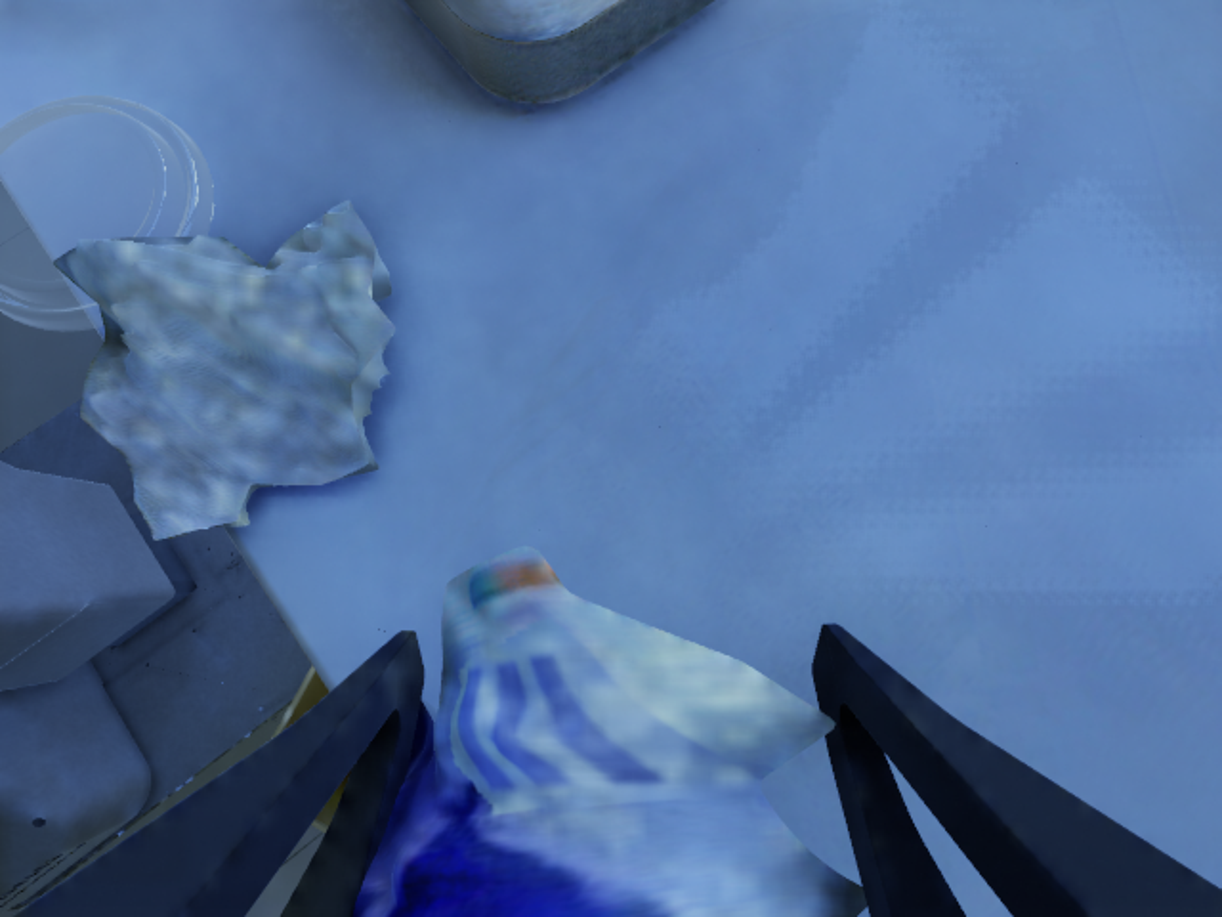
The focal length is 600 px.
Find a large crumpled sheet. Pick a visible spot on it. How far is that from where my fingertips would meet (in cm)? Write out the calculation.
Where the fingertips would meet: pixel (616, 649), depth ≈ 12.4 cm
Large crumpled sheet: pixel (230, 402), depth ≈ 18.0 cm
Ahead = object depth - fingertip depth = 18.0 - 12.4 = 5.6 cm
Right of the fingertips ≈ -11.6 cm
Down from the fingertips ≈ -5.7 cm
Distance = sqrt(ahead^2 + right^2 + down^2) = sqrt(5.6^2 + (-11.6)^2 + (-5.7)^2) = 14.1 cm
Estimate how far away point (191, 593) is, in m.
0.745
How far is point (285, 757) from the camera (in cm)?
8.2
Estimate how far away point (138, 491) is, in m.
0.173
